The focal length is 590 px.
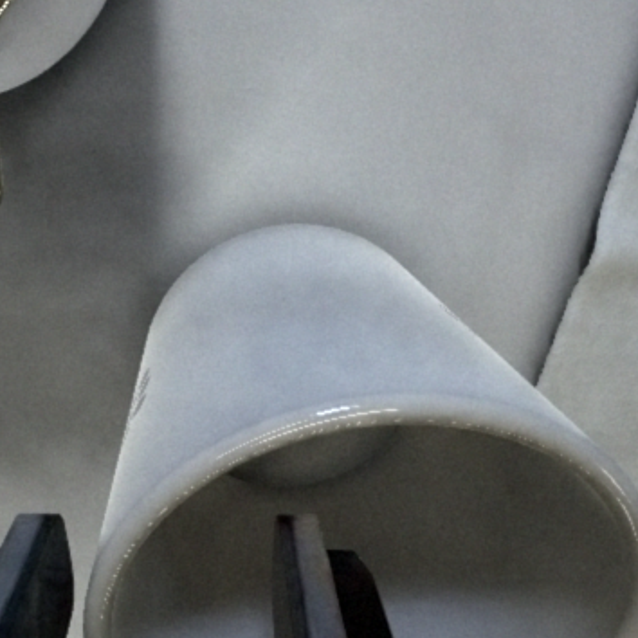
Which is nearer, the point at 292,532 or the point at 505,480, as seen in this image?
the point at 292,532

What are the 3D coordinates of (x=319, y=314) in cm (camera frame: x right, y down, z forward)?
(0.0, 0.0, 9.2)

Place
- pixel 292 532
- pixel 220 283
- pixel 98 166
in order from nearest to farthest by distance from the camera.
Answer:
pixel 292 532, pixel 220 283, pixel 98 166

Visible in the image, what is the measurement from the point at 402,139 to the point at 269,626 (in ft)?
0.387

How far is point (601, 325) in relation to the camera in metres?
0.177

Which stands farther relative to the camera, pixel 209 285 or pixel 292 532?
pixel 209 285

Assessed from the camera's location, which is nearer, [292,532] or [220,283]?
[292,532]

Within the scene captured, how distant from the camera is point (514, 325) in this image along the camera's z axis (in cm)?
17.7

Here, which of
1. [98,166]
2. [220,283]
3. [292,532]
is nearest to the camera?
[292,532]

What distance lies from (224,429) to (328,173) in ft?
0.325

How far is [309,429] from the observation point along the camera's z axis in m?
0.065

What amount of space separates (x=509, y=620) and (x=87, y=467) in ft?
0.405

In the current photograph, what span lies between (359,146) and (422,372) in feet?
0.303

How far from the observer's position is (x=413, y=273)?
167mm

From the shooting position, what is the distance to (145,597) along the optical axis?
0.098 metres

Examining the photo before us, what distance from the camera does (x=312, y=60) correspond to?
0.145m

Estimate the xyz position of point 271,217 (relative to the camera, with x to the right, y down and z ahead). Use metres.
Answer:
(-0.013, -0.024, 0.155)

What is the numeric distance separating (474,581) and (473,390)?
2.72 inches

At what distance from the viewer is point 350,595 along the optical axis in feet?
0.256

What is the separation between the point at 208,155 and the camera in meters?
0.147

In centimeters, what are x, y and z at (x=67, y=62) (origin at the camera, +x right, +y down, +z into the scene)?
(-5.7, -5.6, 13.5)

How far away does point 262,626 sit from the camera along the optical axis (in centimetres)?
12.2

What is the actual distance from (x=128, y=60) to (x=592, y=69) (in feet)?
0.344
